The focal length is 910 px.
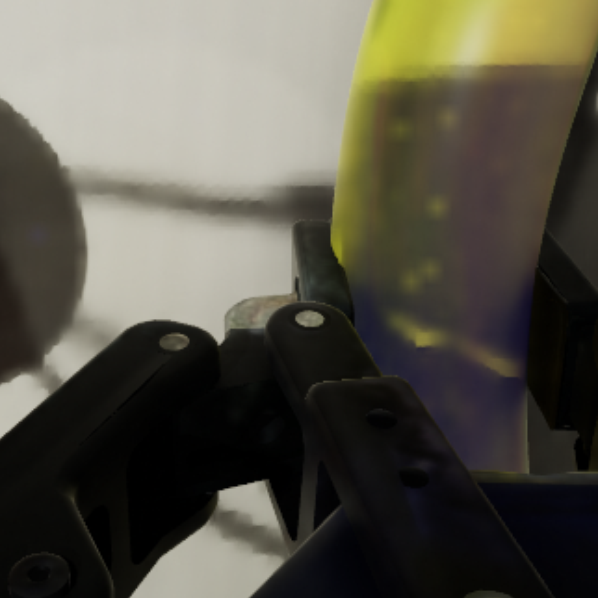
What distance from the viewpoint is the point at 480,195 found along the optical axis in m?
0.134

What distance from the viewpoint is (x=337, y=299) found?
13.8 centimetres

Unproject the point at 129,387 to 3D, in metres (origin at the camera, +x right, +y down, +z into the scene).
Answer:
(-0.021, 0.010, 0.109)

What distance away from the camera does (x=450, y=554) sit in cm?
8.2

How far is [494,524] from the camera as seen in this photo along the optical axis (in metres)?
0.085

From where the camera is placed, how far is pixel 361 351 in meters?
0.119

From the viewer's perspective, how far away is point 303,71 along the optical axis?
7.18 inches

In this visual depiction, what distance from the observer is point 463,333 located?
14.1 centimetres

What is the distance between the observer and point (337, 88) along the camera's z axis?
0.603 ft

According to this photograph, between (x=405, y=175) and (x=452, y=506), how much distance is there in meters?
0.062

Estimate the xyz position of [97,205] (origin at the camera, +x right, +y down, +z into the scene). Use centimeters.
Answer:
(-4.2, -2.0, 18.6)

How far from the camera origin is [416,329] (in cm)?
14.2

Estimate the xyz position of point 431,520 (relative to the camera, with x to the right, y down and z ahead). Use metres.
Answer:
(0.011, 0.019, 0.086)
